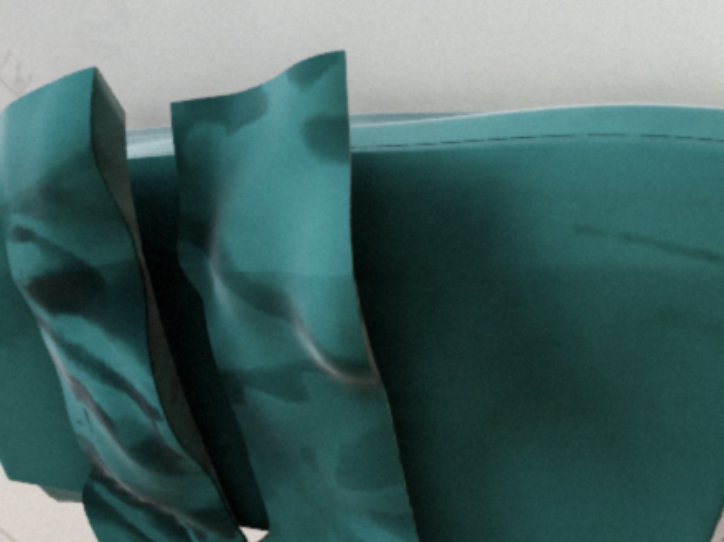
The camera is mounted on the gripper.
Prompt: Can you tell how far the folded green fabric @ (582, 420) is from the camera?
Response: 14.6 cm

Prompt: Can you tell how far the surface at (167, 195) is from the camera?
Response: 15.8 cm

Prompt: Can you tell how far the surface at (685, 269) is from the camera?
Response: 13.0 cm

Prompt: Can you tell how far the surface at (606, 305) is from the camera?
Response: 13.6 cm

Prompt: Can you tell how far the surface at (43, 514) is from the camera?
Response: 122.1 cm

